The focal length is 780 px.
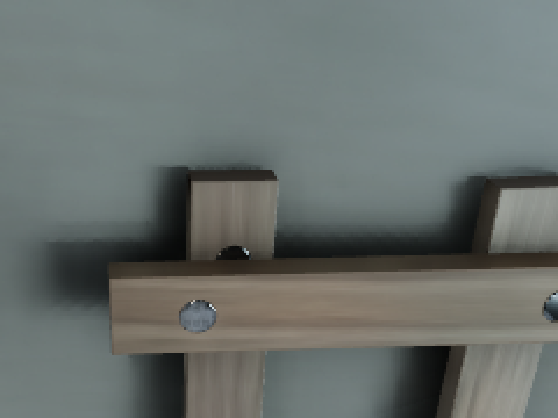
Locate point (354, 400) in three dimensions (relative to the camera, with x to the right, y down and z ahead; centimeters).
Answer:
(1.7, 4.8, 19.5)

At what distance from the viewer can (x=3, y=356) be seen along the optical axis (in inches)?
6.69

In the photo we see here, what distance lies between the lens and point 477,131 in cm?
16.7

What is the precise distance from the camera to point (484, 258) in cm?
16.8

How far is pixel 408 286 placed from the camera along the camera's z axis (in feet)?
0.530

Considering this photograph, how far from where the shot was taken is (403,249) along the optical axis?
0.177m

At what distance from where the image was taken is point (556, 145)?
17.2 cm

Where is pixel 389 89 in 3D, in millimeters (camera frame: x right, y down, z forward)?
(20, -23, 159)

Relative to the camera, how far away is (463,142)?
16.8cm

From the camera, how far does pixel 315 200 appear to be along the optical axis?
167mm
